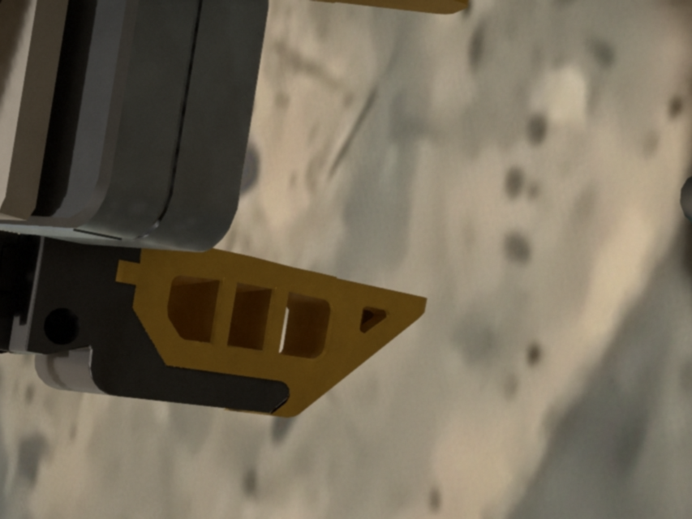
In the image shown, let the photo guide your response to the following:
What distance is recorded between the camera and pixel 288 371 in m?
0.407

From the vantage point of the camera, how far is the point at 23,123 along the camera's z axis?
322 mm

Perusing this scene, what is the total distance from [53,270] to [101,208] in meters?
0.068

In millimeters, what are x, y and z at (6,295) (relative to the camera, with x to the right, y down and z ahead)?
(-57, 6, 403)

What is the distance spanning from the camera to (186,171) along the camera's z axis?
32.6 cm

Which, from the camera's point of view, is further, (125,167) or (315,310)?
(315,310)

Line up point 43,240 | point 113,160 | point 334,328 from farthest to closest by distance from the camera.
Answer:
point 334,328
point 43,240
point 113,160

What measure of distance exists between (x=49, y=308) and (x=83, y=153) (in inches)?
2.66

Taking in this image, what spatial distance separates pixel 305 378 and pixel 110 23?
10.5 cm

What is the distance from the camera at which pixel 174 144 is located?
1.065 ft

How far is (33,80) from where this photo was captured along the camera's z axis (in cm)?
32.2

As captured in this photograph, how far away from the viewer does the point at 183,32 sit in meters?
0.324

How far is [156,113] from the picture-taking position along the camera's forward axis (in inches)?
12.68

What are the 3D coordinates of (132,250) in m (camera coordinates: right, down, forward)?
(-0.035, -0.002, 0.389)

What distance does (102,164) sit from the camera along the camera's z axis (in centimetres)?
31.8

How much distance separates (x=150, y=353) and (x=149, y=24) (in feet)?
0.276

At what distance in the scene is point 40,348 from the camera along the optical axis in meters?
0.384

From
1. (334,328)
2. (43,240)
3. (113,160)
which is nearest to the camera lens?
(113,160)

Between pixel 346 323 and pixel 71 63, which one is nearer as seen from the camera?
pixel 71 63

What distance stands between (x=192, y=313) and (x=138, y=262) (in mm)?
29

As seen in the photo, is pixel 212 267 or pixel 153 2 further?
pixel 212 267

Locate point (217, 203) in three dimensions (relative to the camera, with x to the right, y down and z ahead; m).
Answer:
(-0.018, -0.008, 0.329)

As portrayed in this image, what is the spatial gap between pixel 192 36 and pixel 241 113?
0.043 ft
